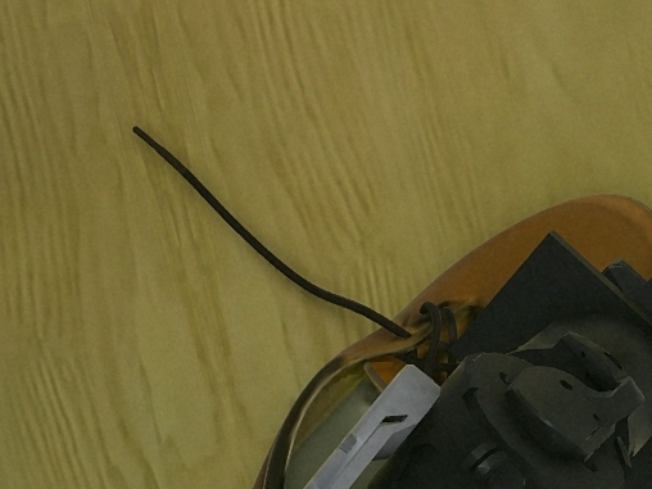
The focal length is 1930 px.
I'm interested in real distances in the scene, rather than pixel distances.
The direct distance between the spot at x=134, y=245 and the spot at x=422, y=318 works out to 19.2 centimeters.
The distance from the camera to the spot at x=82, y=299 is 104.9 centimeters.
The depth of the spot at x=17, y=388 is 104.3 centimeters.
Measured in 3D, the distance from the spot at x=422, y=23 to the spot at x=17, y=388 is 29.6 centimeters.
